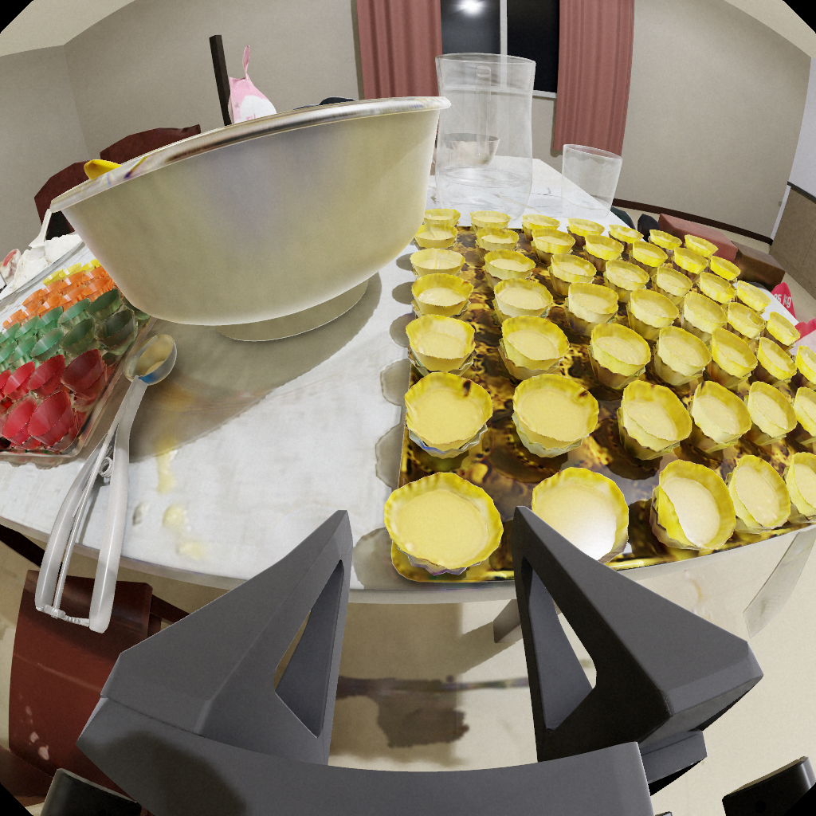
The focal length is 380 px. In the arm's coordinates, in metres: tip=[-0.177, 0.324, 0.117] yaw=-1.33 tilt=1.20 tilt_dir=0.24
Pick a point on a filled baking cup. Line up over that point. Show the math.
Filled baking cup: pixel (429, 517)
Spot straight below the gripper: (431, 559)
Offset right in the image ≈ 0.000 m
Offset up in the image ≈ 0.017 m
Image right, in the arm's axes = (cos(yaw), sin(yaw)) = (cos(-1.33), sin(-1.33)) = (0.238, -0.971)
Image up, in the arm's axes = (-sin(yaw), cos(yaw)) = (0.971, 0.238)
Move = offset right · image right + offset up · image up = 0.000 · (0.238, -0.971) + 0.017 · (0.971, 0.238) = (0.017, 0.004) m
New position = tip + move = (-0.177, 0.324) + (0.017, 0.004) = (-0.160, 0.328) m
Distance to move = √(0.017² + 0.004²) = 0.017 m
Lined up to begin with (within 0.02 m)? 0.017 < 0.02, so yes
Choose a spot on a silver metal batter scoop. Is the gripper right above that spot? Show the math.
Silver metal batter scoop: pixel (152, 358)
Spot straight below the gripper: (431, 559)
Offset right in the image ≈ -0.205 m
Offset up in the image ≈ 0.142 m
Image right, in the arm's axes = (cos(yaw), sin(yaw)) = (cos(-1.33), sin(-1.33)) = (0.238, -0.971)
Image up, in the arm's axes = (-sin(yaw), cos(yaw)) = (0.971, 0.238)
Move = offset right · image right + offset up · image up = -0.205 · (0.238, -0.971) + 0.142 · (0.971, 0.238) = (0.089, 0.233) m
New position = tip + move = (-0.177, 0.324) + (0.089, 0.233) = (-0.088, 0.557) m
Distance to move = √(0.089² + 0.233²) = 0.249 m
Lined up (within 0.02 m)? 0.249 ≥ 0.02, so no
